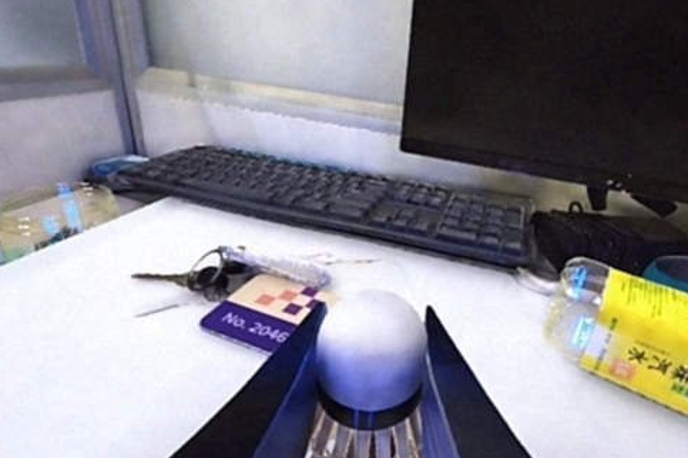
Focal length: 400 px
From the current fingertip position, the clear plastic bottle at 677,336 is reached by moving 15.2 cm right, 8.6 cm down and 7.4 cm forward.
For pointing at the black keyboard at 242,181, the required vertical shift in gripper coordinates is down.
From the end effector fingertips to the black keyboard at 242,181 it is 36.8 cm.
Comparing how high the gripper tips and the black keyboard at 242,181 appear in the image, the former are lower.
